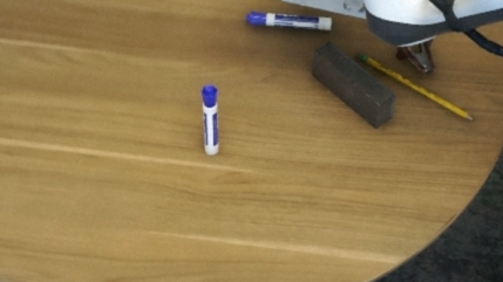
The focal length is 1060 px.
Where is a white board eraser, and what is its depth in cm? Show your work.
Location: (375, 105)
Endpoints: (313, 51), (392, 117)
Size in the image = √((392 − 313)² + (117 − 51)²) = 103 px
Real size ≈ 13.6 cm
Distance from the camera = focal length × real size / size in the image = 1060 × 13.6 / 103 = 140.0 cm
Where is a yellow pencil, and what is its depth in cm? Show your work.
Location: (410, 84)
Endpoints: (355, 52), (473, 120)
Size in the image = √((473 − 355)² + (120 − 52)²) = 136 px
Real size ≈ 18.7 cm
Distance from the camera = focal length × real size / size in the image = 1060 × 18.7 / 136 = 145.8 cm
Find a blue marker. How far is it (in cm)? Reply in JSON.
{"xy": [211, 148], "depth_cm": 134.2}
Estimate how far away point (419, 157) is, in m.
1.350
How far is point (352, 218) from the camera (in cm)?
128.7
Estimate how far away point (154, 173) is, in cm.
133.3
